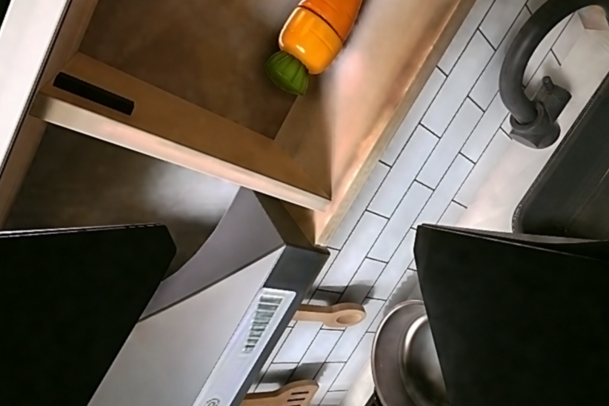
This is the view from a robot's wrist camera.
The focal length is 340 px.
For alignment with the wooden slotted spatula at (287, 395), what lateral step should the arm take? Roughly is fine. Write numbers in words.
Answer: Left: five centimetres.
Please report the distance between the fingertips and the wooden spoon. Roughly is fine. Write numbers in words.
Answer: Twenty-nine centimetres.
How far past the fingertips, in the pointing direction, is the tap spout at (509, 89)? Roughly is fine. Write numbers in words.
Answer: Twenty-two centimetres.
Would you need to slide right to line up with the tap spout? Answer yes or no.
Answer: Yes.
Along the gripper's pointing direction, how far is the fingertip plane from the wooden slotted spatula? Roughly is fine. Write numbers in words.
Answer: Eight centimetres.
